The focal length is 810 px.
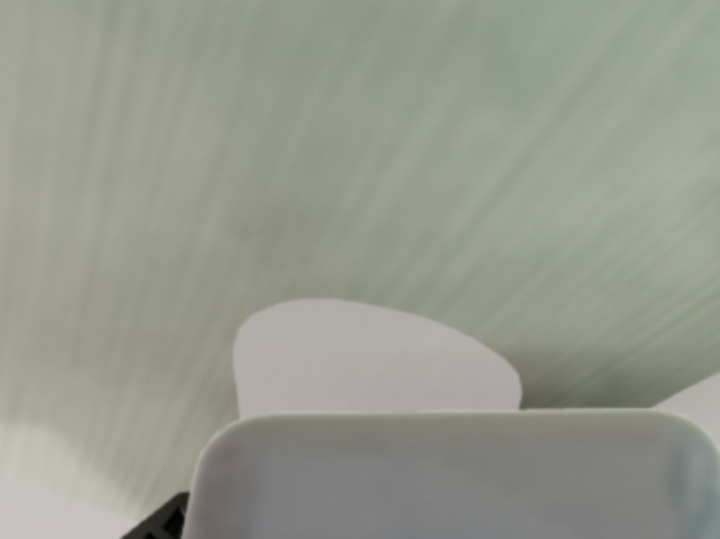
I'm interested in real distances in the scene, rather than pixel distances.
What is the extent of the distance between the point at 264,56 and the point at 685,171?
0.149ft

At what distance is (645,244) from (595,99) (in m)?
0.03

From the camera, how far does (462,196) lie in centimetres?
9.1

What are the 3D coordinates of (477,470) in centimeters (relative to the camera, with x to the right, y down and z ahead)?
(1.4, 2.4, 9.5)

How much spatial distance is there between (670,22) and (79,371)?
0.10 m

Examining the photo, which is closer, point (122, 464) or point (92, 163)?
point (92, 163)

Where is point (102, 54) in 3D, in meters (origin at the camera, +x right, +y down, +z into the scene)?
(-0.023, -0.020, 0.080)

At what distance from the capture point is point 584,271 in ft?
0.33

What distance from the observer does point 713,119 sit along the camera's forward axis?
0.08 meters

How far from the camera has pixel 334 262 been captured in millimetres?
103

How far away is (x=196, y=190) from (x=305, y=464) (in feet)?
0.11

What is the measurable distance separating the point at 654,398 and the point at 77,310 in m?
0.09

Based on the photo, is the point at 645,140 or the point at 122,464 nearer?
the point at 645,140

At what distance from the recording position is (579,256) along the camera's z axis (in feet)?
0.32

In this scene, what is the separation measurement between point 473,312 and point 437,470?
2.3 cm

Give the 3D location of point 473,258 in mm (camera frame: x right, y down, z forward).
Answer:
(14, -1, 100)

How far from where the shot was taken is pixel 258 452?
0.330 ft

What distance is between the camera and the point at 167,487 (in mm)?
169

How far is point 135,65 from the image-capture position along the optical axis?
8.0 cm

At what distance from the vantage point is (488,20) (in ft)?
0.23
